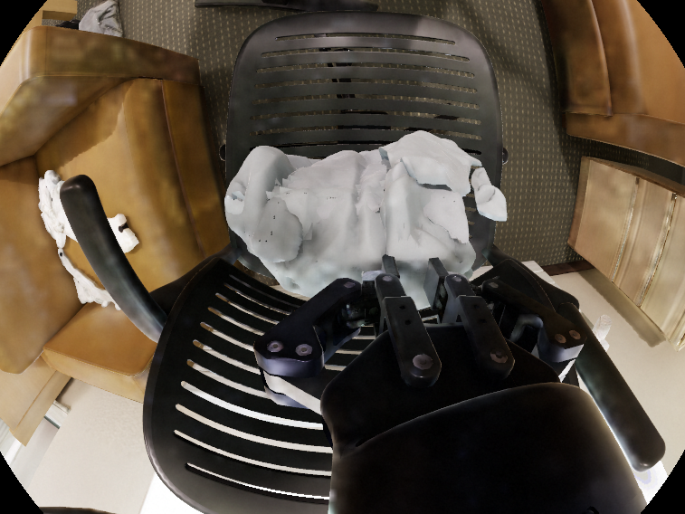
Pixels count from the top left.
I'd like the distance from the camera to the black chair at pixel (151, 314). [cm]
24.8 cm
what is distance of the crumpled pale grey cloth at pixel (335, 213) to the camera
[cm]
16.8 cm
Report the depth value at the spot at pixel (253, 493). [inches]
7.2 in
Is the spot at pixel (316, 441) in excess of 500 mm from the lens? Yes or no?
No
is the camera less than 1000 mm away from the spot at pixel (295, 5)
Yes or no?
Yes
